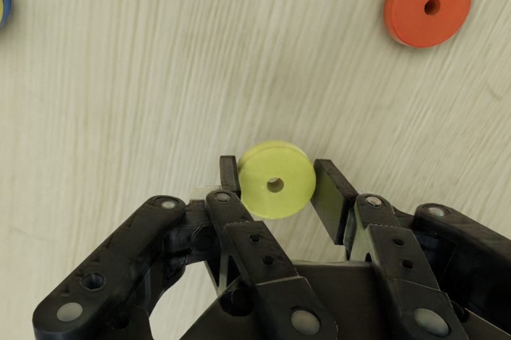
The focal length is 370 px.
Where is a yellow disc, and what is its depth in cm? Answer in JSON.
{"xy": [253, 189], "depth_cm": 16.3}
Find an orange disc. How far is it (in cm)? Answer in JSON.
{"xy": [399, 0], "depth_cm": 16.7}
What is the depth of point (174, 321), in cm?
25.6
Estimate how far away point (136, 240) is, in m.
0.099
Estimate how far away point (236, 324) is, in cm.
7.8
